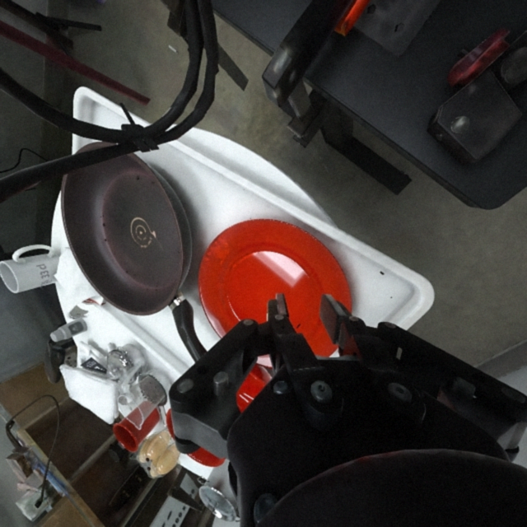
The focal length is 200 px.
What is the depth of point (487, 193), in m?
0.158
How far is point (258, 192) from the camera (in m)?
0.280
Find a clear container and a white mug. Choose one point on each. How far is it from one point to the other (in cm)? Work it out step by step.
Clear container: at (133, 410), depth ≈ 50.1 cm
White mug: at (44, 265), depth ≈ 53.3 cm
Gap across the image ≈ 43.8 cm
Depth gap = 53.3 − 50.1 = 3.2 cm
Total distance = √(gap across the image² + depth gap²) = √(43.8² + 3.2²) = 43.9 cm
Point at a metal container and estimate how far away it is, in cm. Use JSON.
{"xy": [132, 353], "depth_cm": 52.1}
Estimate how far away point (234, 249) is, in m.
0.332
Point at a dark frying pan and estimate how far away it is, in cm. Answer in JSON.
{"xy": [116, 252], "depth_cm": 46.2}
